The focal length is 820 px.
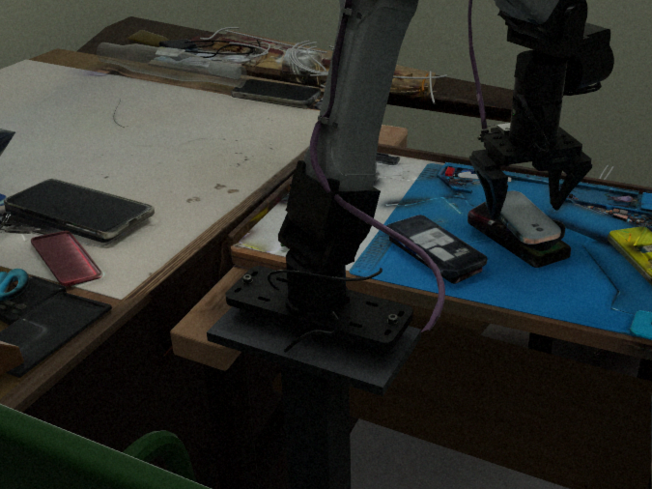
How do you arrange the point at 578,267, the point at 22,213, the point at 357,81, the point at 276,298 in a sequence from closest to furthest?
the point at 357,81 → the point at 276,298 → the point at 578,267 → the point at 22,213

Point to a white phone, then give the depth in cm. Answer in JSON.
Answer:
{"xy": [514, 207], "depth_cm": 105.8}

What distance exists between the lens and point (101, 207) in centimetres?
109.2

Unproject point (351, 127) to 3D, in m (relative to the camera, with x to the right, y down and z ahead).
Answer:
(0.024, -0.112, 0.783)

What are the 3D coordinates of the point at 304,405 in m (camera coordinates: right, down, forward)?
(-0.024, 0.179, 0.920)

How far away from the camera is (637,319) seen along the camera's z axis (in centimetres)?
91.1

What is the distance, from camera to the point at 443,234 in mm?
1049

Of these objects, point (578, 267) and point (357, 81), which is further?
point (578, 267)

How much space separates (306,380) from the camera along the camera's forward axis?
89.8 cm

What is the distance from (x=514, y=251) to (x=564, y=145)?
5.77 inches

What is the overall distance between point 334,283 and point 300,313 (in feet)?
0.168

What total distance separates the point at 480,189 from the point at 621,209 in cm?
19.5

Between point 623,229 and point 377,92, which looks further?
point 623,229

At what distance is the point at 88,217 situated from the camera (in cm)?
106.6

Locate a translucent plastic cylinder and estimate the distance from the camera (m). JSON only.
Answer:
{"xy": [180, 66], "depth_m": 1.557}

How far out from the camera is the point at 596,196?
1165 mm

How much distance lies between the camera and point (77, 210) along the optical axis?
42.68 inches

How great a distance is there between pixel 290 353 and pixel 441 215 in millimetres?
367

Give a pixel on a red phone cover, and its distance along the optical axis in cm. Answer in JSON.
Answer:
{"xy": [74, 270], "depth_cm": 98.4}

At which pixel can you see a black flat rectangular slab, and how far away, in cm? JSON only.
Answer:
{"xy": [64, 324], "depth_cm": 88.1}

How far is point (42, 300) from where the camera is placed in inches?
36.13
